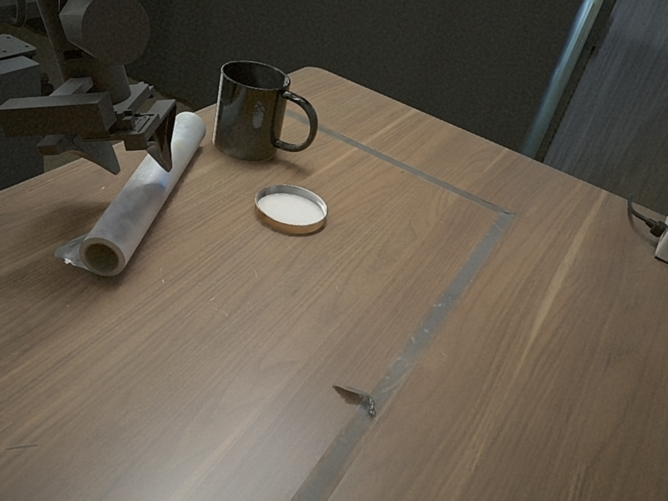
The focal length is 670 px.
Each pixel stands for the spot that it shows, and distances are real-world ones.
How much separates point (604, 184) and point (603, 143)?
0.453 ft

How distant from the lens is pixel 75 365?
0.562 metres

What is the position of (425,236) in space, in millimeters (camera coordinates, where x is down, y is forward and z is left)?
(-18, 846, -115)

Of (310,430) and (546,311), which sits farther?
(546,311)

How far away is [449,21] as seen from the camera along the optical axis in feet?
7.201

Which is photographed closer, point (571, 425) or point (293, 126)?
point (571, 425)

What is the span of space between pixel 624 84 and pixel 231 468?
76.74 inches

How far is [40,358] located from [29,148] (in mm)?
611

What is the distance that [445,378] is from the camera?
64.7 centimetres

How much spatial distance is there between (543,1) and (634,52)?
0.313 metres

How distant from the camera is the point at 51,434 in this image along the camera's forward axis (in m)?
0.504

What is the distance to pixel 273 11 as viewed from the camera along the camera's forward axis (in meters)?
2.514

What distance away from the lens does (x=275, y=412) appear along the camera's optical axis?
0.568 metres

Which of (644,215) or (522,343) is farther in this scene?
(644,215)

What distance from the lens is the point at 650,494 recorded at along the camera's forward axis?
1.918 ft

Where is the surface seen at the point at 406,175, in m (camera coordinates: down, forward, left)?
(-0.108, 0.968, -0.105)

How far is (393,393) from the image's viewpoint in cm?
61.5
